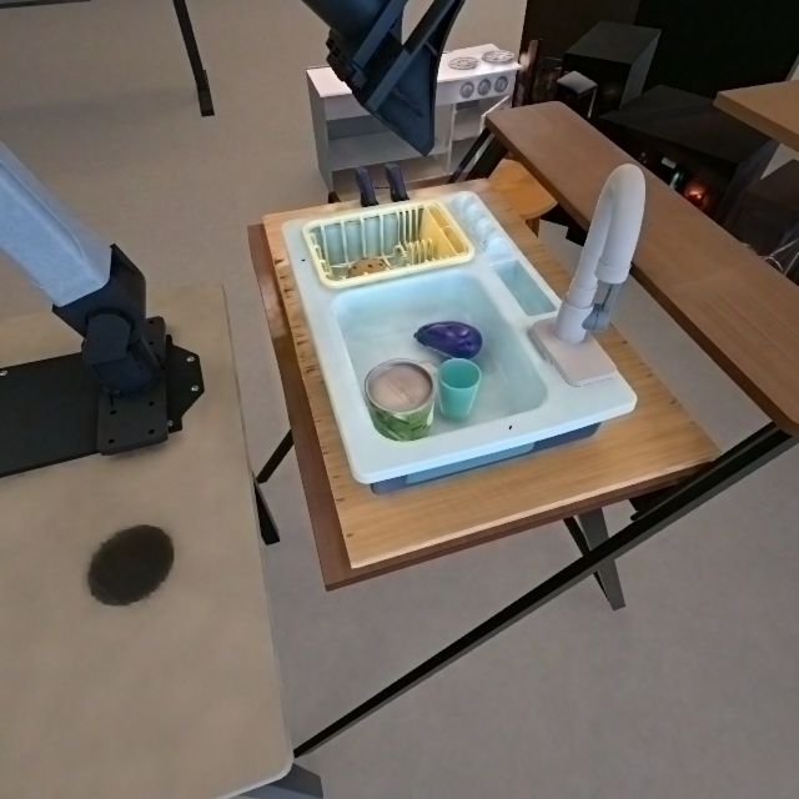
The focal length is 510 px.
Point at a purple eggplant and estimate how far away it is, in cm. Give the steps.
Location: (465, 335)
Edge pixels: (419, 327), (481, 348)
Size in the image = √((481 − 419)² + (348 − 327)²) = 65 px
Real size ≈ 7.2 cm
Depth = focal length × real size ÷ size in the image = 510 × 7.2 ÷ 65 = 56.5 cm
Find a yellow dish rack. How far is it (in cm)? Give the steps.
Location: (435, 237)
Edge pixels: (310, 257), (460, 227)
Size in the image = √((460 − 310)² + (257 − 227)²) = 153 px
Real size ≈ 18.3 cm
Depth = focal length × real size ÷ size in the image = 510 × 18.3 ÷ 153 = 61.0 cm
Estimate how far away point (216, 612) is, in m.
0.435
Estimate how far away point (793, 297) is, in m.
0.517
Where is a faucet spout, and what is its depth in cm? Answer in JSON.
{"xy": [613, 224], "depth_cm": 33.1}
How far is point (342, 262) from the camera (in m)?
0.668
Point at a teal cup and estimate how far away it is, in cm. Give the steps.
Location: (460, 390)
Edge pixels: (459, 358), (459, 419)
Size in the image = 419 − 358 = 61 px
Real size ≈ 6.0 cm
Depth = focal length × real size ÷ size in the image = 510 × 6.0 ÷ 61 = 50.2 cm
